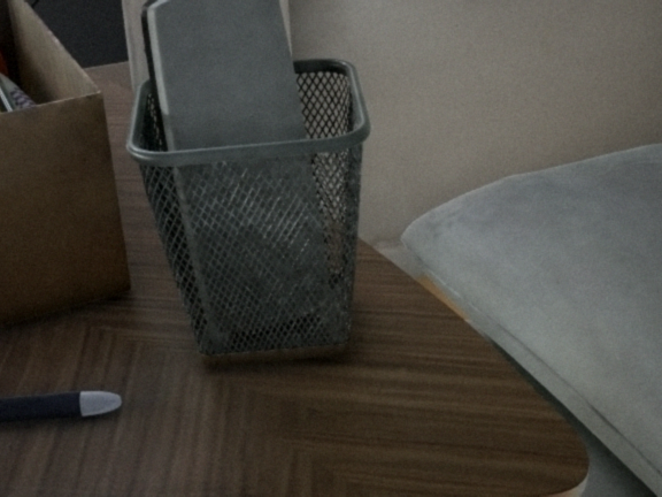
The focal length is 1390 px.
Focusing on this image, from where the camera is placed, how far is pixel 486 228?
1199 millimetres

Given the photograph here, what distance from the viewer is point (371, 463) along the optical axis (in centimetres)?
54.5

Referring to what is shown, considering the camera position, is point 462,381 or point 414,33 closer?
point 462,381

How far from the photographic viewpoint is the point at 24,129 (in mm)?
622

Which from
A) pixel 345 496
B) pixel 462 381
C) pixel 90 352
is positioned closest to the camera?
pixel 345 496

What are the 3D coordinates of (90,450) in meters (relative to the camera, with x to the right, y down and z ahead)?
(-0.098, 0.082, 0.565)

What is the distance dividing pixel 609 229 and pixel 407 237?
7.73 inches

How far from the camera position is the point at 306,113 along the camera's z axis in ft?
8.03

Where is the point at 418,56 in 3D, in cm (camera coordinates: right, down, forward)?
(15.6, -33.9, 246.9)

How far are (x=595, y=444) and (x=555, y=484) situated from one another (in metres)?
0.61

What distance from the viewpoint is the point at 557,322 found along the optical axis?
1098 mm

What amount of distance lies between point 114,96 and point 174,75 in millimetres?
363

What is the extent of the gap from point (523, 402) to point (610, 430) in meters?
0.50

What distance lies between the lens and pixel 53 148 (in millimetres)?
632

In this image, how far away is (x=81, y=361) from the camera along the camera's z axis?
62.9cm

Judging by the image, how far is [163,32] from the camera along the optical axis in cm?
58.7

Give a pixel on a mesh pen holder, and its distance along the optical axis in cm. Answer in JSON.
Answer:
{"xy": [309, 342], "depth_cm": 61.1}

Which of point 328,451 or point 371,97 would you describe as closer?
point 328,451
